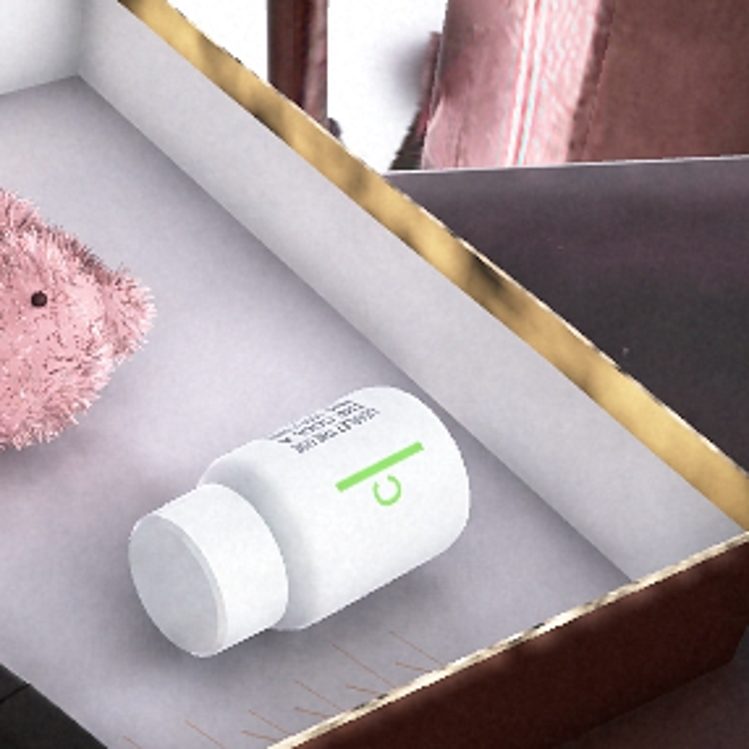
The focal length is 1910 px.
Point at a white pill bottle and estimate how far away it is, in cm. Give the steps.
Position in the image: (276, 532)
Opposite edges: (141, 602), (455, 445)
Size in pixels = sqrt((455 - 141)^2 + (602 - 445)^2) = 351 px
Physical size ≈ 6.1 cm
Depth = focal length * physical size / size in pixels = 1910 * 6.1 / 351 = 33.2 cm
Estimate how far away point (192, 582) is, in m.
0.315
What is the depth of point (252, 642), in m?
0.338
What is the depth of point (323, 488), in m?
0.321
